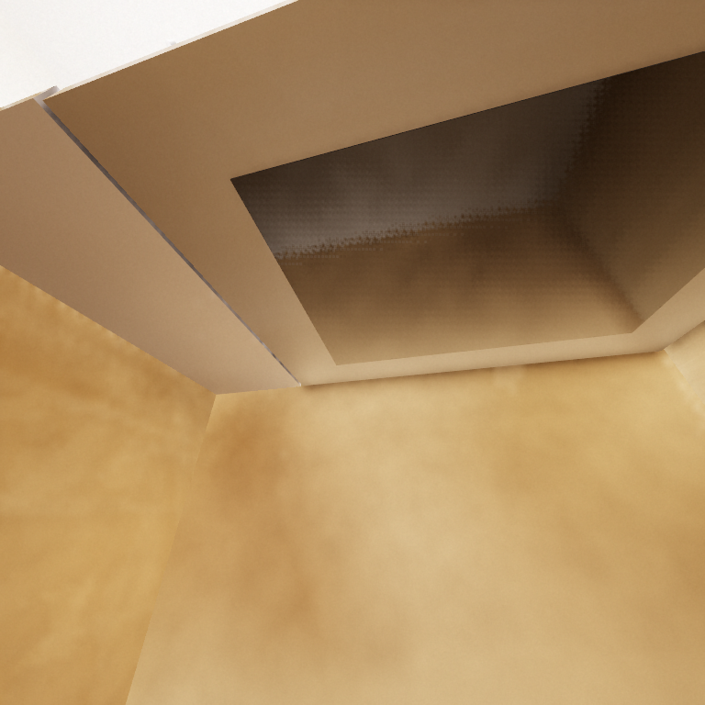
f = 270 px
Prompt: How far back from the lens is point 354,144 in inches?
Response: 3.2 inches

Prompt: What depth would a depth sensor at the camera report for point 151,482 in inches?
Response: 7.1 inches

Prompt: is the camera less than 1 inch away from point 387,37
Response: nope

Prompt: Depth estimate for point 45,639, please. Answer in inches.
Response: 4.8 inches

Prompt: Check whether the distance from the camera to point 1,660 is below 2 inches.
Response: nope

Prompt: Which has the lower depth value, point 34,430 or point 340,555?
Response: point 34,430

